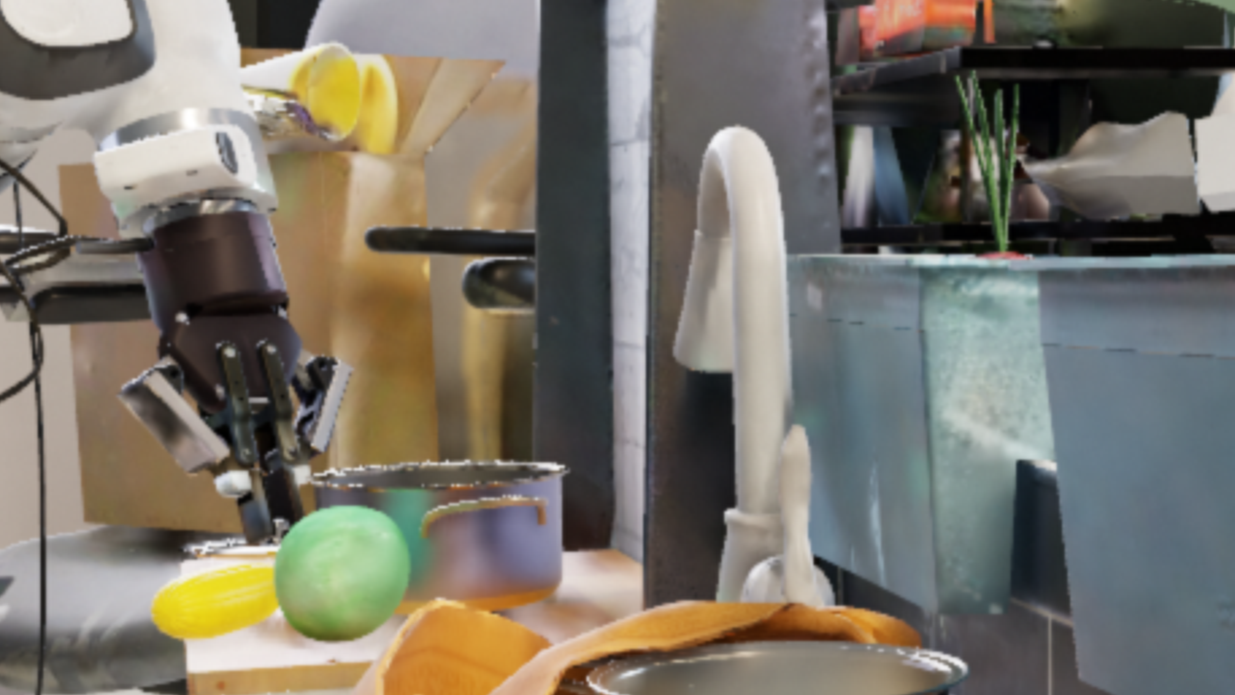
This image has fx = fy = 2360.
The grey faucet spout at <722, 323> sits 37.5 in from the camera.
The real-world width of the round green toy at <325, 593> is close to 2.3 in.
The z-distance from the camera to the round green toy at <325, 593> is 41.2 in.
